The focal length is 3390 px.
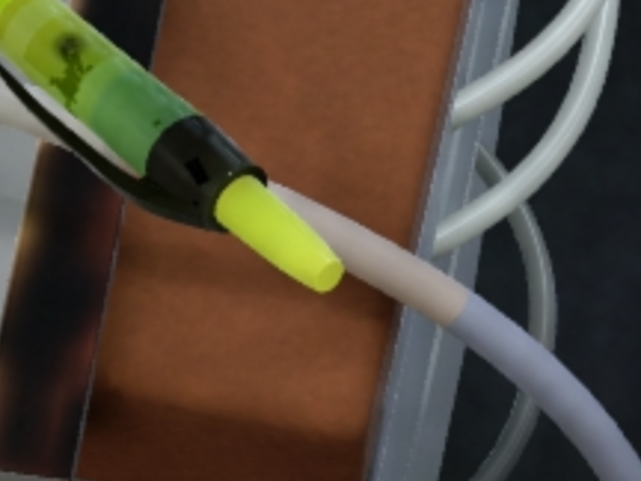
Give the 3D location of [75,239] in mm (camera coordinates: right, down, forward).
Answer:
(-46, 0, 638)

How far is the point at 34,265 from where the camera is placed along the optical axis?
634 millimetres

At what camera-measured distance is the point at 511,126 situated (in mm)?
1381

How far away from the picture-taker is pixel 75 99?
0.509 m

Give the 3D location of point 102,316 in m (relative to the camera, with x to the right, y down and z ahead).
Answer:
(-0.040, 0.014, 0.629)

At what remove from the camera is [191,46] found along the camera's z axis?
0.675 meters

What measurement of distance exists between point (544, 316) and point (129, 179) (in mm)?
447

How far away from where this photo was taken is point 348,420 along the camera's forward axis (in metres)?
0.626

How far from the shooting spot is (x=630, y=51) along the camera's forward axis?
1407mm

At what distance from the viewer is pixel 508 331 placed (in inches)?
25.32

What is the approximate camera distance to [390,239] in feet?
2.133

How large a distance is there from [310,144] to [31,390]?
82 millimetres

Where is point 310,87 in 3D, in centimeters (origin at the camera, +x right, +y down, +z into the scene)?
(-0.2, -3.0, 67.0)

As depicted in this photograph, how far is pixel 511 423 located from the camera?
3.006 feet

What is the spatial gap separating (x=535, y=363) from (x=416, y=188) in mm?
42
